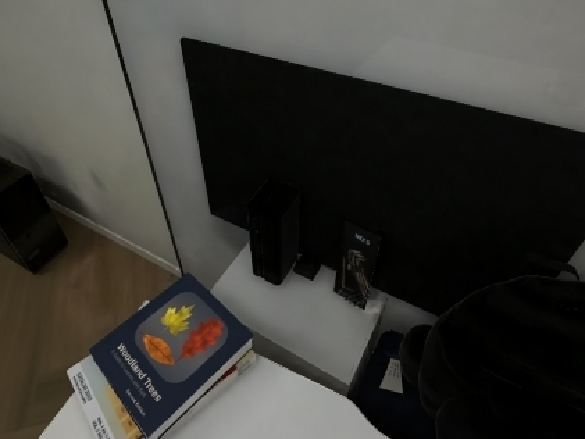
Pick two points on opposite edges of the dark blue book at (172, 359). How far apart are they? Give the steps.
Actual size ≈ 20.5 cm
Opposite edges: (131, 316), (205, 394)
Apparent size = √((205 - 131)² + (394 - 316)²) = 108 px
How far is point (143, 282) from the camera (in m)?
1.812
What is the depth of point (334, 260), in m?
1.147
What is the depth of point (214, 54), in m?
0.931
